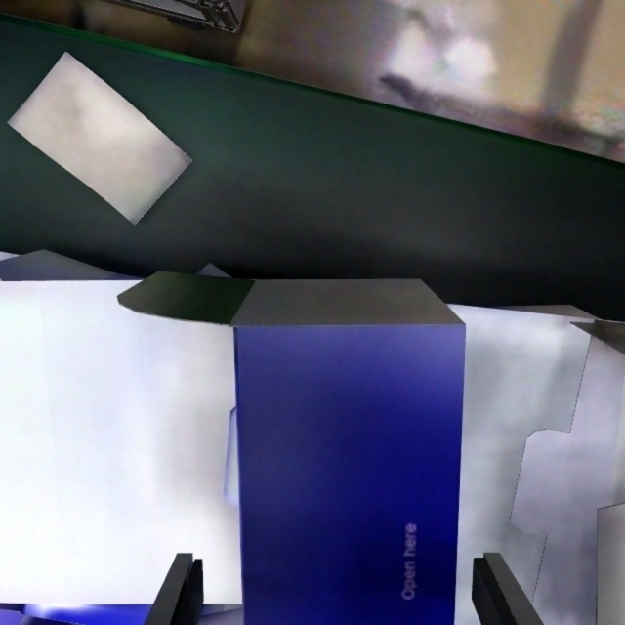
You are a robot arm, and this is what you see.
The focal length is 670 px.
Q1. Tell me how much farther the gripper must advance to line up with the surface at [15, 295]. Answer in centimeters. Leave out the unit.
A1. 6.8

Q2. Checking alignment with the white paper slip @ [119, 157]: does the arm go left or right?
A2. left

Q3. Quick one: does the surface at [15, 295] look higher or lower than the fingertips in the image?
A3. higher

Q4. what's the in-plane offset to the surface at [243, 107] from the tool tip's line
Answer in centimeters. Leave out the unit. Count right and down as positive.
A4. [-3.6, -13.4]

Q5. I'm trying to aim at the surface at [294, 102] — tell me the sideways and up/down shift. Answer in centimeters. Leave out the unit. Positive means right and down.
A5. [-1.4, -13.6]

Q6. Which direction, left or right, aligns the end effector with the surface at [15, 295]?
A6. left

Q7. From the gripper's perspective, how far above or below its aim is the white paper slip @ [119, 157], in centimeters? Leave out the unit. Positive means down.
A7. -11.3

